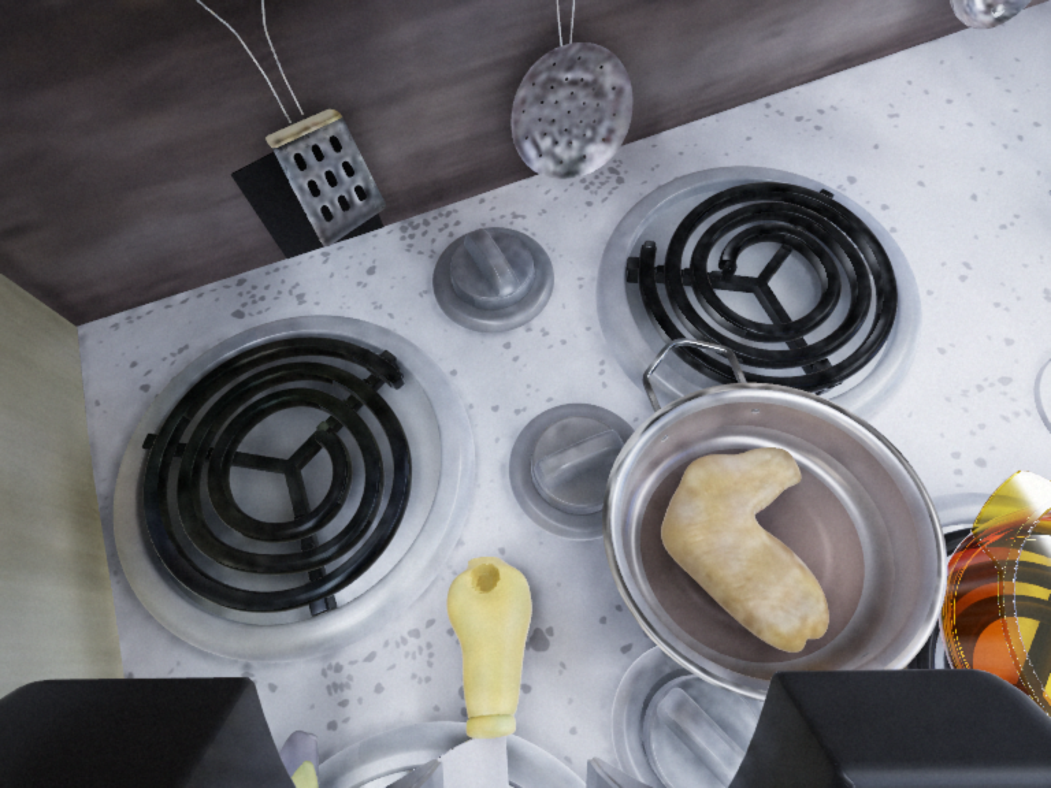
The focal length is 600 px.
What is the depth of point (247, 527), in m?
0.21
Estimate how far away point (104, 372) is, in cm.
25.8
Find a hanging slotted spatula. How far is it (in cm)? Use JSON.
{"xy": [309, 136], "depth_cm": 21.3}
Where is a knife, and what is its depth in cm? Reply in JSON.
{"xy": [486, 608], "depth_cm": 19.7}
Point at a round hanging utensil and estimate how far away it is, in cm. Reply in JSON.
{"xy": [594, 144], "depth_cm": 25.9}
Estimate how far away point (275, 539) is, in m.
0.21
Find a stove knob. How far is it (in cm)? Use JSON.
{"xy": [491, 279], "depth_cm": 25.0}
